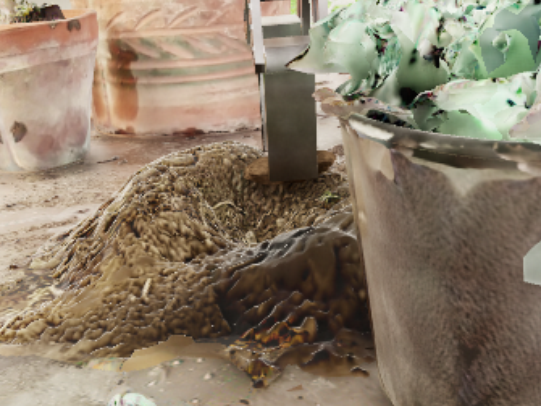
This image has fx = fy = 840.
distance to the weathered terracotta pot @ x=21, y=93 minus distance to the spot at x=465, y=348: 12.9 in
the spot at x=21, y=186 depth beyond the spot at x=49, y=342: 8.9 in
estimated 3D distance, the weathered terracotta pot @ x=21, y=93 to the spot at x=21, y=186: 2.5 in
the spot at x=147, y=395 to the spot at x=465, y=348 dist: 4.7 in
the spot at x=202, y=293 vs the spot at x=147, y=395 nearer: the spot at x=147, y=395
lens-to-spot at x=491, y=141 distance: 8.3 in
